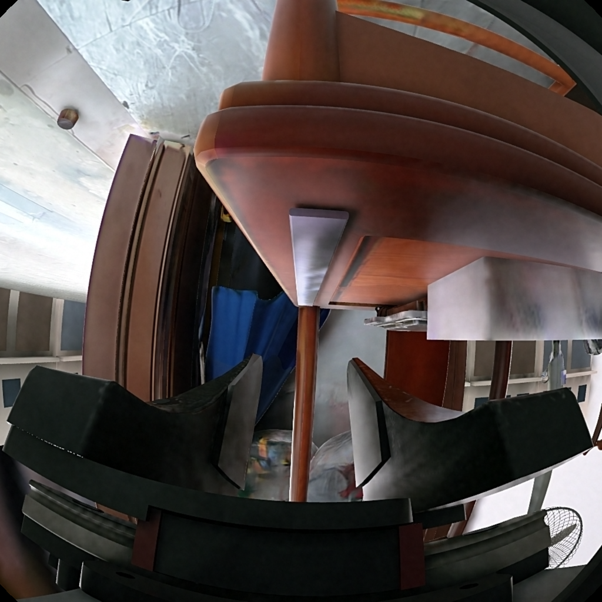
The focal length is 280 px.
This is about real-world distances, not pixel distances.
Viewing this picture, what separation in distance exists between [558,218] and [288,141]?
3.81 inches

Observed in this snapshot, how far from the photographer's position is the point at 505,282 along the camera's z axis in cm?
13.7

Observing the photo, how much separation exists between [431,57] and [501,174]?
0.226 ft

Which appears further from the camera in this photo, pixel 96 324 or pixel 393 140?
pixel 96 324

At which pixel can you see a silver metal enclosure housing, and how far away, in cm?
[402,310], 30.5 cm

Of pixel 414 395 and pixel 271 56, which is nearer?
pixel 271 56

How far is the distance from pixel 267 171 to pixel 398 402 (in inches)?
3.05

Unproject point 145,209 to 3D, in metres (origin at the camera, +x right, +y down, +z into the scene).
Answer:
(-0.348, -0.205, 0.551)

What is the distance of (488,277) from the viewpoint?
0.456 feet

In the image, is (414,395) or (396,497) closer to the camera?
(396,497)

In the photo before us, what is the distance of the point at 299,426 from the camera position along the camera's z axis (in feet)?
1.388

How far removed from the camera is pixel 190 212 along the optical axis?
670mm

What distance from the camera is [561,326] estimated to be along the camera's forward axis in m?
0.128

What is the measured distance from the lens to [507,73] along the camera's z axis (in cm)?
7.8

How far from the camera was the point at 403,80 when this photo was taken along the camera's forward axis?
0.252 feet

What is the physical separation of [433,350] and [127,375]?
0.593 metres

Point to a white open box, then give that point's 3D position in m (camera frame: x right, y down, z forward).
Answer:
(566, 306), at (0.174, 0.004, 0.129)

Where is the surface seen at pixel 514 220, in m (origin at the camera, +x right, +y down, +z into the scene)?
(0.078, -0.029, 0.080)

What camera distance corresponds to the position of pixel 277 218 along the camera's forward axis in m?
0.106
